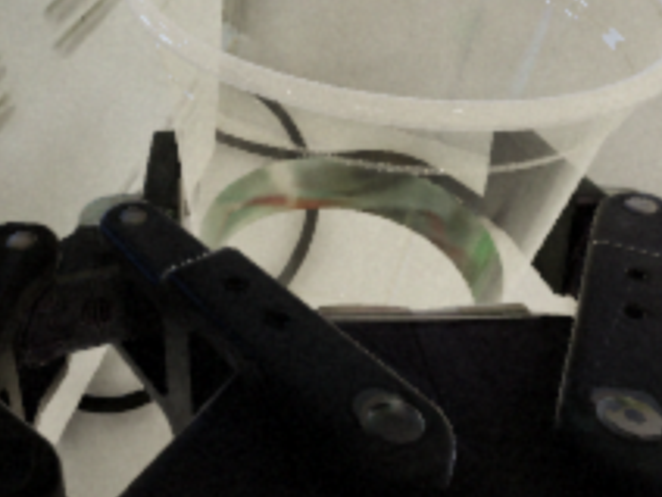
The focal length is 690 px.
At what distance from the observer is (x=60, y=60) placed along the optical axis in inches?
5.87

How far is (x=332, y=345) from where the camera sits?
8.5cm

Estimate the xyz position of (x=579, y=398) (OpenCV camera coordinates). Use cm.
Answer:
(2.6, 1.5, 8.5)

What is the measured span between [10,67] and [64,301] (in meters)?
0.054

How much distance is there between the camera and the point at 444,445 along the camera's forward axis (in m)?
0.076

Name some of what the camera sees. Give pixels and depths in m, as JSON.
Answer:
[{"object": "clear plastic cup", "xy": [320, 39], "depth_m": 0.161}]

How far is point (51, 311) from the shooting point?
0.110 m

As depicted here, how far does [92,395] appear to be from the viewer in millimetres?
250

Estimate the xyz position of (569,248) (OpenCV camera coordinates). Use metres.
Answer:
(0.043, -0.002, 0.142)

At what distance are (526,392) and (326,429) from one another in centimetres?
2.9

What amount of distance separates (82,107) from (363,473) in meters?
0.128

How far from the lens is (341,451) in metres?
0.076

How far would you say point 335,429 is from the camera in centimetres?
7.6

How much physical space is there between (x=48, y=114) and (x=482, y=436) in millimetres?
116

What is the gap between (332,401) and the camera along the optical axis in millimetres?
79
